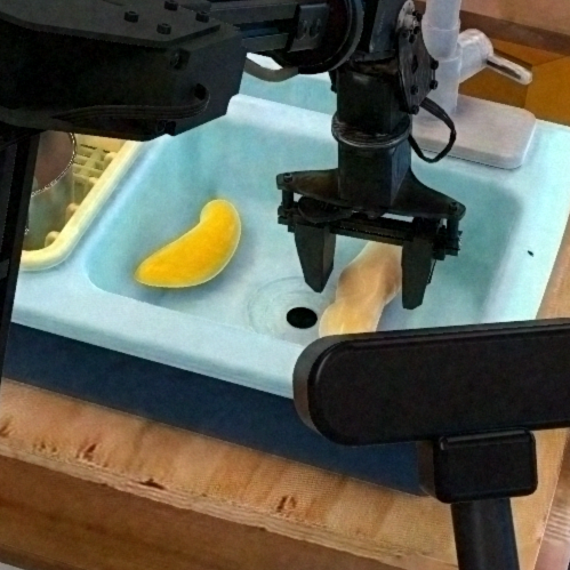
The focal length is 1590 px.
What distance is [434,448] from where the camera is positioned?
41.2cm

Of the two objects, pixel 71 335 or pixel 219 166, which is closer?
pixel 71 335

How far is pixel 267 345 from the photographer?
77.5cm

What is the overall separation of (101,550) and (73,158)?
0.20 m

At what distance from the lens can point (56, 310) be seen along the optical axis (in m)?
0.79

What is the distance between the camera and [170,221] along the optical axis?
36.35 inches

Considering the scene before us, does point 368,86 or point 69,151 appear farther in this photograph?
point 69,151

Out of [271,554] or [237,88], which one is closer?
[237,88]

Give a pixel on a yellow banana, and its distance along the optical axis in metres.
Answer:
(207,248), 0.874 metres

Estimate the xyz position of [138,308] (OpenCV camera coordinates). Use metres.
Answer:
(-0.073, 0.012, 0.790)

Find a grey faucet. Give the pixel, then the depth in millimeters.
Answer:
[479, 127], 909 millimeters

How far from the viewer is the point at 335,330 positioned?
837mm

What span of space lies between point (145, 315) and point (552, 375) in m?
0.39

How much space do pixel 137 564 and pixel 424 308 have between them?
0.720 feet

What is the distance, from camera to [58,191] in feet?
2.75

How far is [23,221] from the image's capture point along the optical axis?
0.52m

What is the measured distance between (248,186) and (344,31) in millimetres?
273

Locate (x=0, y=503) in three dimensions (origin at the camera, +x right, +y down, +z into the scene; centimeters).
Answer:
(-14.5, 11.1, 81.4)

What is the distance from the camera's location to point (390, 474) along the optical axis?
80.6cm
